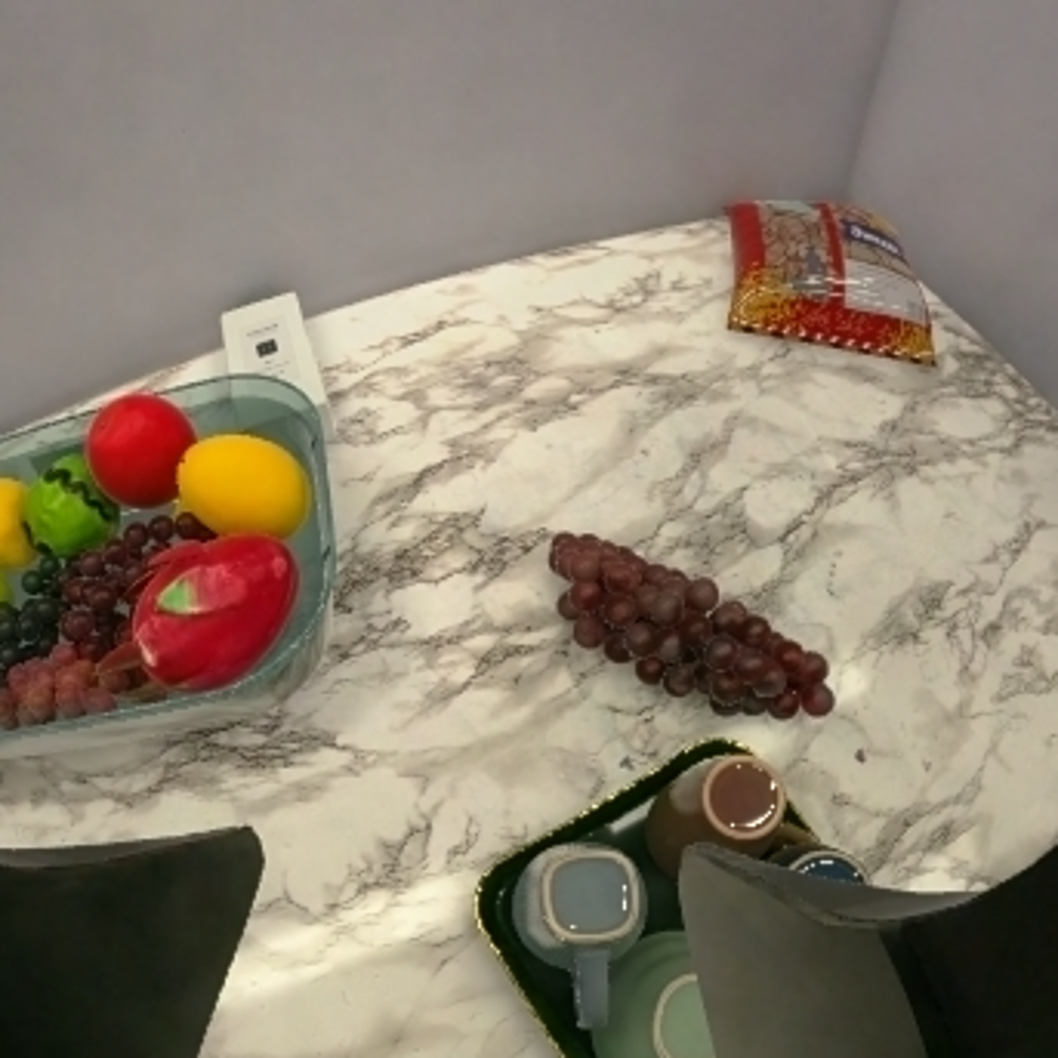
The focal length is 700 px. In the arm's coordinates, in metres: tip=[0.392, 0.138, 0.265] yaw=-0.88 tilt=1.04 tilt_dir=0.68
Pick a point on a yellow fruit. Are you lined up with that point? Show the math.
Yellow fruit: at (266, 470)
Going straight down, the gripper lands at: (504, 916)
Offset right in the picture ≈ -0.148 m
Offset up in the picture ≈ 0.237 m
Picture right, in the arm's axes = (cos(yaw), sin(yaw)) = (cos(-0.88), sin(-0.88)) = (0.637, -0.771)
Picture up, in the arm's axes = (-sin(yaw), cos(yaw)) = (0.771, 0.637)
Move = offset right * picture right + offset up * picture up = -0.148 * (0.637, -0.771) + 0.237 * (0.771, 0.637) = (0.088, 0.265) m
New position = tip + move = (0.392, 0.138) + (0.088, 0.265) = (0.480, 0.403) m
Length of the move = sqrt(0.088^2 + 0.265^2) = 0.279 m
Lined up (within 0.02 m)? 0.279 >= 0.02, so no
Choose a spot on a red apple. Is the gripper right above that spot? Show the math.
Red apple: at (137, 436)
Going straight down, the gripper lands at: (504, 916)
Offset right in the picture ≈ -0.240 m
Offset up in the picture ≈ 0.253 m
Picture right, in the arm's axes = (cos(yaw), sin(yaw)) = (cos(-0.88), sin(-0.88)) = (0.637, -0.771)
Picture up, in the arm's axes = (-sin(yaw), cos(yaw)) = (0.771, 0.637)
Move = offset right * picture right + offset up * picture up = -0.240 * (0.637, -0.771) + 0.253 * (0.771, 0.637) = (0.042, 0.346) m
New position = tip + move = (0.392, 0.138) + (0.042, 0.346) = (0.434, 0.484) m
Length of the move = sqrt(0.042^2 + 0.346^2) = 0.349 m
Lined up (within 0.02 m)? 0.349 >= 0.02, so no
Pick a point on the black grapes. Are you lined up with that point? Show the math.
Black grapes: at (41, 624)
Going straight down, the gripper lands at: (504, 916)
Offset right in the picture ≈ -0.323 m
Offset up in the picture ≈ 0.149 m
Picture right, in the arm's axes = (cos(yaw), sin(yaw)) = (cos(-0.88), sin(-0.88)) = (0.637, -0.771)
Picture up, in the arm's axes = (-sin(yaw), cos(yaw)) = (0.771, 0.637)
Move = offset right * picture right + offset up * picture up = -0.323 * (0.637, -0.771) + 0.149 * (0.771, 0.637) = (-0.091, 0.344) m
New position = tip + move = (0.392, 0.138) + (-0.091, 0.344) = (0.301, 0.482) m
Length of the move = sqrt((-0.091)^2 + 0.344^2) = 0.356 m
Lined up (within 0.02 m)? 0.356 >= 0.02, so no
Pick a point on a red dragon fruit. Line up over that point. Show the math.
Red dragon fruit: at (205, 584)
Going straight down, the gripper lands at: (504, 916)
Offset right in the picture ≈ -0.164 m
Offset up in the picture ≈ 0.154 m
Picture right, in the arm's axes = (cos(yaw), sin(yaw)) = (cos(-0.88), sin(-0.88)) = (0.637, -0.771)
Picture up, in the arm's axes = (-sin(yaw), cos(yaw)) = (0.771, 0.637)
Move = offset right * picture right + offset up * picture up = -0.164 * (0.637, -0.771) + 0.154 * (0.771, 0.637) = (0.014, 0.225) m
New position = tip + move = (0.392, 0.138) + (0.014, 0.225) = (0.406, 0.363) m
Length of the move = sqrt(0.014^2 + 0.225^2) = 0.225 m
Lined up before moving (within 0.02 m)? 0.225 >= 0.02, so no
